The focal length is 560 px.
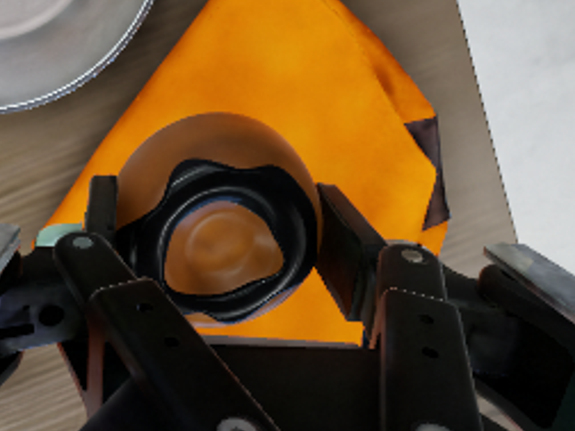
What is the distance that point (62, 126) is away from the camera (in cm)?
20.7

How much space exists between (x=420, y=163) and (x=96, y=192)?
0.124m

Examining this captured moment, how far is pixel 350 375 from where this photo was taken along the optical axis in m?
0.101

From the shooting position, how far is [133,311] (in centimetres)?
9.2

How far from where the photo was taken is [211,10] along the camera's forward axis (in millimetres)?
189

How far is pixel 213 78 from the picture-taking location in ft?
0.645

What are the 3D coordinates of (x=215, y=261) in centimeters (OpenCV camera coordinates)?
(-2.1, 1.2, 15.7)

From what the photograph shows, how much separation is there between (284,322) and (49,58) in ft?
0.497

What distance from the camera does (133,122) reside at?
20.1 centimetres

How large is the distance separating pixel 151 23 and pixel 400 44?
0.097 meters

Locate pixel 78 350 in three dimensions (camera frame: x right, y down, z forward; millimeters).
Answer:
(-46, 30, 119)

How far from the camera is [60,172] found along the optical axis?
0.216 metres

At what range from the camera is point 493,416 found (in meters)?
0.337

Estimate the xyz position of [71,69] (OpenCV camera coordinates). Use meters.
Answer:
(-0.075, -0.051, 0.179)

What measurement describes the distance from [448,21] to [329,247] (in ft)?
0.390

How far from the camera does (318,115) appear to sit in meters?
0.216

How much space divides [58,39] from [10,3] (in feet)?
0.077
